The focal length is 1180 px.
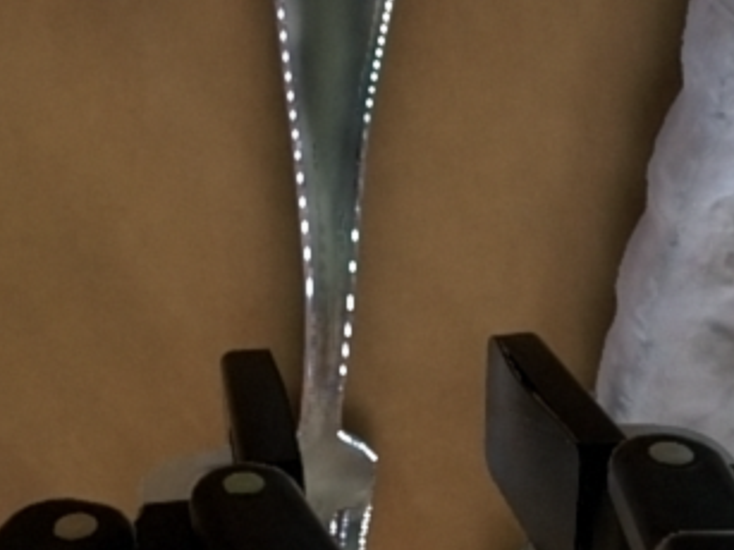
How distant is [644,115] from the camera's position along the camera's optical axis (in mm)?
217

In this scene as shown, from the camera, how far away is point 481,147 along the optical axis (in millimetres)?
214

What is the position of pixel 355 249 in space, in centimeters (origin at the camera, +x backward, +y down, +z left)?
(-21.0, -0.4, 0.3)

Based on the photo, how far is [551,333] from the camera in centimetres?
24.6

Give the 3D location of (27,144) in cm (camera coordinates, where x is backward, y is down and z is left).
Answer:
(-19.6, -2.3, 5.8)

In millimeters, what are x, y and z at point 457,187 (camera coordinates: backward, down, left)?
(-219, -16, -16)

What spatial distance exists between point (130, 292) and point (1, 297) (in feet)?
0.081

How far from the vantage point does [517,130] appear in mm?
213

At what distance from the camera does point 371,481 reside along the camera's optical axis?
0.850 feet

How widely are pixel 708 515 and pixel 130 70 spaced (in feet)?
0.379

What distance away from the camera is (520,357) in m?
0.164

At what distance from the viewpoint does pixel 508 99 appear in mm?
209

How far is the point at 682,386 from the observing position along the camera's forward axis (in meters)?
0.224

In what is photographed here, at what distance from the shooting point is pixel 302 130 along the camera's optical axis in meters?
0.197
